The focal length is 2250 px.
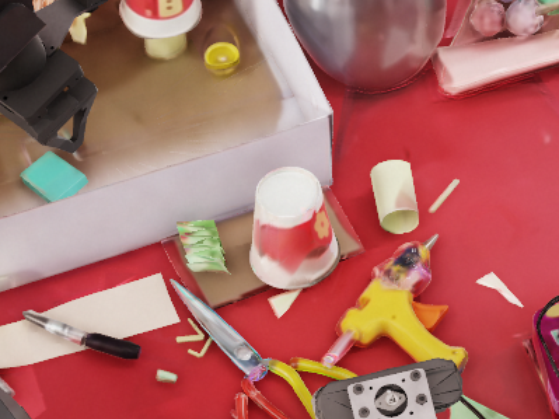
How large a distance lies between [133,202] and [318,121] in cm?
17.0

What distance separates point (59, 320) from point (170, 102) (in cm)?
25.1

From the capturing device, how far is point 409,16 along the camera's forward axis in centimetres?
199.0

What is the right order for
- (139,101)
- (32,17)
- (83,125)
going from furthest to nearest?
(139,101), (83,125), (32,17)

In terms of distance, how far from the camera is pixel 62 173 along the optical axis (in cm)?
198.1

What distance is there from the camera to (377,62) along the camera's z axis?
2005mm

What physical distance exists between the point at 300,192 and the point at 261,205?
36 mm

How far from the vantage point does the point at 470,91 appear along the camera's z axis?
2.016m

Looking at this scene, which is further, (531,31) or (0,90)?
(531,31)

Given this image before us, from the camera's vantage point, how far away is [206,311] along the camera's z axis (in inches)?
73.98

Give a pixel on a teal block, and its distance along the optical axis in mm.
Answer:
(42, 178), 1978 mm

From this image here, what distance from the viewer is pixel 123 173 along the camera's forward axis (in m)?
1.985

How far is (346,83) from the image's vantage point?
79.79 inches

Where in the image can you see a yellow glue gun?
(411, 269)

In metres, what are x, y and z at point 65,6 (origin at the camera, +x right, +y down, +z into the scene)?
(-0.178, -0.169, 1.874)

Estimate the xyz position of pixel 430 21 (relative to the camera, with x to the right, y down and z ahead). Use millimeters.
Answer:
(135, -167, 2001)

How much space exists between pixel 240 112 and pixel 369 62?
0.407 feet

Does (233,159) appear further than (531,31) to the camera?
No

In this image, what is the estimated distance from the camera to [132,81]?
2.053 m
